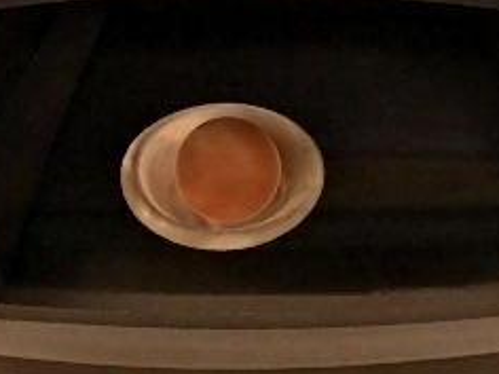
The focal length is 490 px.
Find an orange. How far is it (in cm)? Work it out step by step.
Pixel: (223, 170)
Edge pixels: (175, 169), (280, 169)
Apparent size = 280 - 175 = 105 px
Real size ≈ 7.4 cm
Depth = focal length * real size / apparent size = 490 * 7.4 / 105 = 34.5 cm
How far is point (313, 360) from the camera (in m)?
0.191
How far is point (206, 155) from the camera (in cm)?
32.8
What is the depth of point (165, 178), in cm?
39.2
